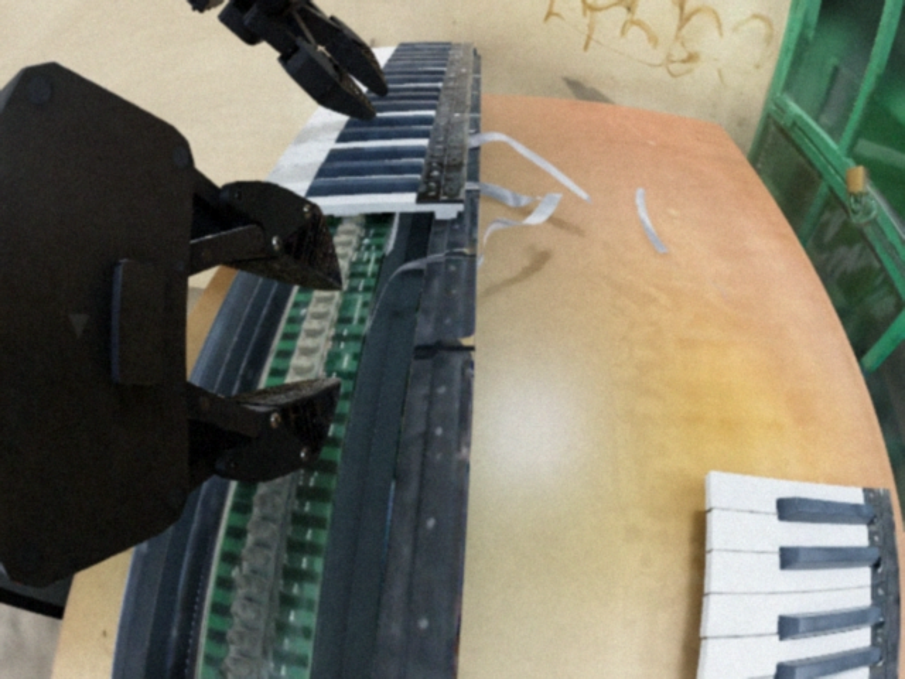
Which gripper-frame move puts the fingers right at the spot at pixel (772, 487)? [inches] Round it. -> In gripper coordinates, the offset from the fingertips to the spot at pixel (772, 487) is 10 in right, 4 in down and 2 in forward.
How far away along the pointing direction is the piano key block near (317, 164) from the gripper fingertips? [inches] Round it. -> To be level with the piano key block near (317, 164), the gripper must still advance 5 in.
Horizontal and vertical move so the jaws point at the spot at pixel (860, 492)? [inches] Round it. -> Aligning the claw with the spot at pixel (860, 492) in the gripper frame takes 13 in right and 4 in down.
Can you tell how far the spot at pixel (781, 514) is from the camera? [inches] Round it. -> The distance from the camera to the spot at pixel (781, 514) is 7 in.
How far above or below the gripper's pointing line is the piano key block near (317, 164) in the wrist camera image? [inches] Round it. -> The gripper's vertical error to the piano key block near (317, 164), expressed in its own frame, is 6 in up.
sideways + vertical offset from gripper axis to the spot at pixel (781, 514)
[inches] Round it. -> Lining the jaws up with the spot at pixel (781, 514) requires a translation of 10 in right and 4 in down.
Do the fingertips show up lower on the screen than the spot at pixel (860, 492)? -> No.
